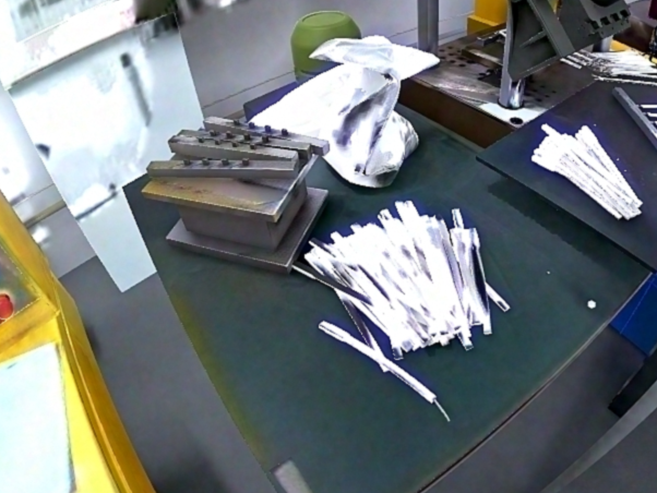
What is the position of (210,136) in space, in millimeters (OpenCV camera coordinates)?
(-165, -150, 617)

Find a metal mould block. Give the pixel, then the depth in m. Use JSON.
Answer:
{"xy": [230, 220], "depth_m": 0.594}

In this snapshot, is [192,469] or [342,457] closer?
[342,457]

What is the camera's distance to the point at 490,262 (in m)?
0.57

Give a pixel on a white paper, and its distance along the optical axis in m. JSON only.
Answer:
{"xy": [27, 379], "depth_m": 0.562}

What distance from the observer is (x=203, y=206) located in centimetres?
55.4

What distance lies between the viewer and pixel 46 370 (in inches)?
22.44

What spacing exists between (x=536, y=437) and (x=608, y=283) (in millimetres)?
903

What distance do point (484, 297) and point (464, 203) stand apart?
17.3 cm

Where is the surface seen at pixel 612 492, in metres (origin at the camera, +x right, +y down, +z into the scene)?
(0.369, 0.332, 0.474)

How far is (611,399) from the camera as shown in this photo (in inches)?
48.68

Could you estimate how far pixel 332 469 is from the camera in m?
0.42

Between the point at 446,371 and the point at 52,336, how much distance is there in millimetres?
565

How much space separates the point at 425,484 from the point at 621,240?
1.198 feet

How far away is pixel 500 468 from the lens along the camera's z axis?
116.7cm

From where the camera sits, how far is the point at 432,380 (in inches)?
18.61

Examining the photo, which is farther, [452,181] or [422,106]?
[422,106]

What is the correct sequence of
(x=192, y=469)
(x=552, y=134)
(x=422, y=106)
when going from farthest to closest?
1. (x=192, y=469)
2. (x=422, y=106)
3. (x=552, y=134)

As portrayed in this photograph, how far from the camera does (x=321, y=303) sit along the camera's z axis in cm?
56.1
